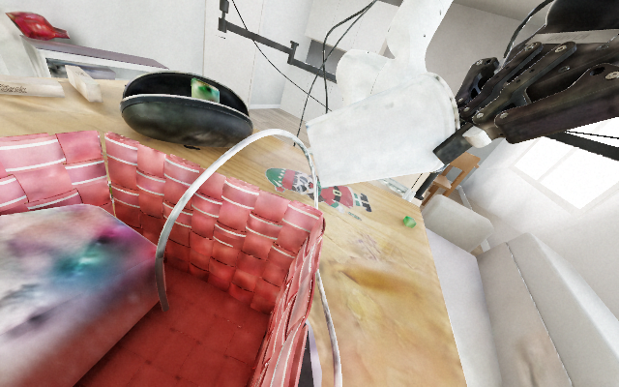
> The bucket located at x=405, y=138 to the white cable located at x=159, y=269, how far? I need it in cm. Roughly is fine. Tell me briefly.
The distance is about 22 cm.
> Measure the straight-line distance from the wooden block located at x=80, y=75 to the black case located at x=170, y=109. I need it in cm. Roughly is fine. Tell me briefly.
Roughly 18 cm in a straight line.
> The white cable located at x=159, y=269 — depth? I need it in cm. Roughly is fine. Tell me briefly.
Somewhere near 10 cm.
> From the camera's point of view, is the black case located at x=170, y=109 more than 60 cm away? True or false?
false
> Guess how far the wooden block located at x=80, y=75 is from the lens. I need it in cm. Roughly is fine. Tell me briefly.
The wooden block located at x=80, y=75 sits about 28 cm away.
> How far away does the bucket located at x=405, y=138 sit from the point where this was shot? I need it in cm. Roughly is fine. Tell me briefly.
About 20 cm.
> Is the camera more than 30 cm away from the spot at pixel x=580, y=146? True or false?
true
